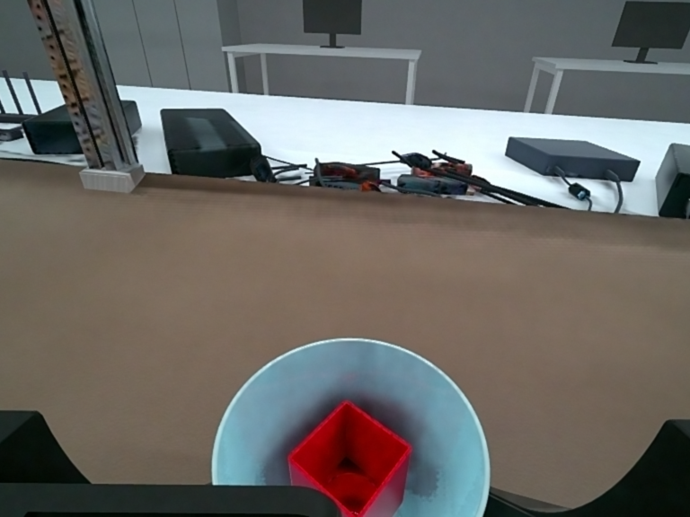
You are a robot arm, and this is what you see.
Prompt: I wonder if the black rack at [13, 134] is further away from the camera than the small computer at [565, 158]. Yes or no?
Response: yes

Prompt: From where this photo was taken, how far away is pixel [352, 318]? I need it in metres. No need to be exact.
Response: 0.28 m.

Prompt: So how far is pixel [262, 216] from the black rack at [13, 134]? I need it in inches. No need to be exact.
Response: It comes to 23 in.

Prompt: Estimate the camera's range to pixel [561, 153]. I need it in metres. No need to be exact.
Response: The depth is 0.59 m.

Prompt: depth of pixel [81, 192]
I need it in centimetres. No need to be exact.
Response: Somewhere near 47 cm.

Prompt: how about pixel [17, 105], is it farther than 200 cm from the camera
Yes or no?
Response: no

